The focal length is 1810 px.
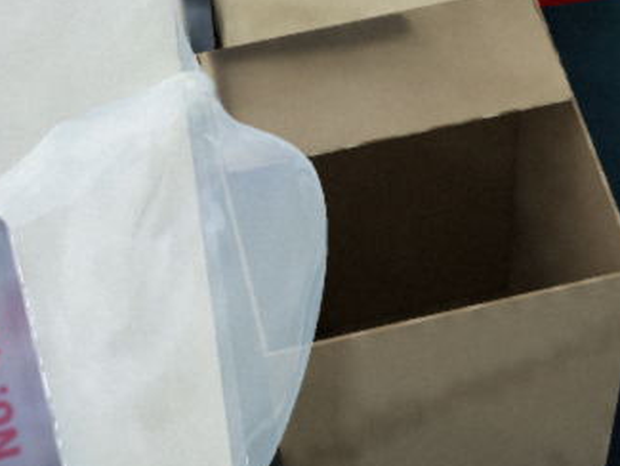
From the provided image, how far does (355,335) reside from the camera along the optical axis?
197.3 cm

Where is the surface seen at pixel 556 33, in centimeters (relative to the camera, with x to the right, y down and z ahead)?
(42.5, -34.5, 310.7)

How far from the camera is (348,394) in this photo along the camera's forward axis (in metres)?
2.081

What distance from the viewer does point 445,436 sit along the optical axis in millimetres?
2232

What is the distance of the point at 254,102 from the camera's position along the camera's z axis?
83.98 inches

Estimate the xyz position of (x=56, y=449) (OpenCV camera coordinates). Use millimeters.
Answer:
(-249, 213, 1785)

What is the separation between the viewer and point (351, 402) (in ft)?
6.885

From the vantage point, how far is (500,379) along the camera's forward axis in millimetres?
2137

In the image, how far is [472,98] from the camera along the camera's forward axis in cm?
210.8

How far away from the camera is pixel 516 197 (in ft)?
8.548

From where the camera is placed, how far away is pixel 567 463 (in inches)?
93.89
